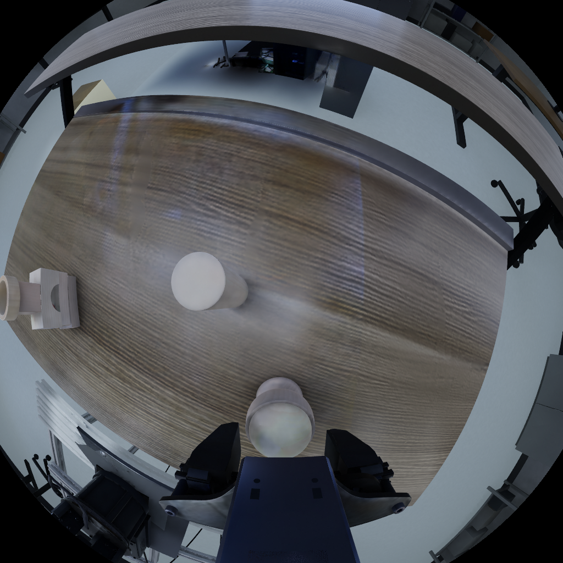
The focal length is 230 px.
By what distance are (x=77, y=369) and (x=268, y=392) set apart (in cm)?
24.8

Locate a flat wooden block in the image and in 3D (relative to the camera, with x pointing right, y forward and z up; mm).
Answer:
(70,284), at (-247, 183, -4)

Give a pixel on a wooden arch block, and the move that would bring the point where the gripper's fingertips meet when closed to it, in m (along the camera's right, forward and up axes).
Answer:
[45, 315], offset (-0.239, 0.022, 0.062)

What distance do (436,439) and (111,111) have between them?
2.176 ft

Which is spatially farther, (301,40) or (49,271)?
(49,271)

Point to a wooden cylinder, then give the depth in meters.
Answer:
(198, 272), 0.107 meters

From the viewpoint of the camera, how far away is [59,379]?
0.590 ft

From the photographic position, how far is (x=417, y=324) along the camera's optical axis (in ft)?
0.65

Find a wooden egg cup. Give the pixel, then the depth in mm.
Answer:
(281, 391), 146 mm

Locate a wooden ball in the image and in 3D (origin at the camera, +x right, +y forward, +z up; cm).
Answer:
(282, 434), at (0.1, 11.2, -9.0)

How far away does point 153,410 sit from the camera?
0.601 ft

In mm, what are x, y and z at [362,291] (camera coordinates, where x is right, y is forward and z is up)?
(74, 199, -9)

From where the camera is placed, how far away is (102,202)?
20.4 cm

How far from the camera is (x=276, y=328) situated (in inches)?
7.67

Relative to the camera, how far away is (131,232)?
0.20 m

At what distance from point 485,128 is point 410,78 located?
0.226ft

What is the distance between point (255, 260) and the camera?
0.20 m

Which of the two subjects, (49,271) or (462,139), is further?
(462,139)

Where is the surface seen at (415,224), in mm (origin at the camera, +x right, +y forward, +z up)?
(144, 208, 62)

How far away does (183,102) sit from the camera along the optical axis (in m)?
0.21

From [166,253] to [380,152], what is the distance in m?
0.25

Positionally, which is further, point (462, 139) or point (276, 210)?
point (462, 139)
